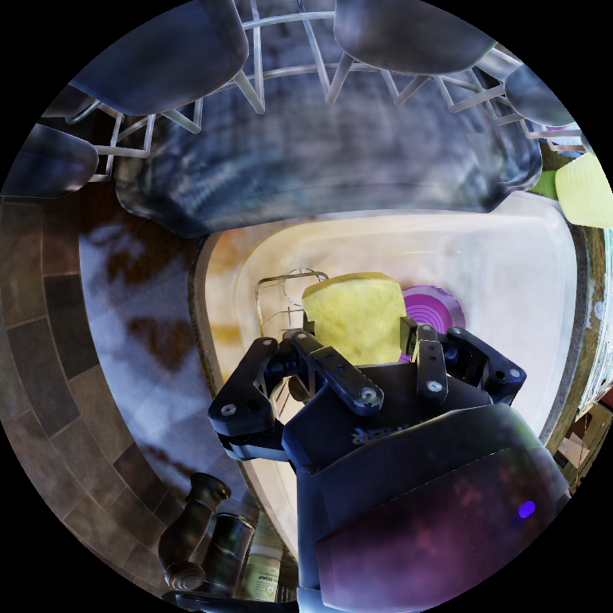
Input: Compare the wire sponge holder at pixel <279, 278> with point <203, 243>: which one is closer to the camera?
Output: Point <203, 243>
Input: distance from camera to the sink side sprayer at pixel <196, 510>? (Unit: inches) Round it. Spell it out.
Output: Five inches
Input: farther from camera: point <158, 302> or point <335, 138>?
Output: Point <158, 302>
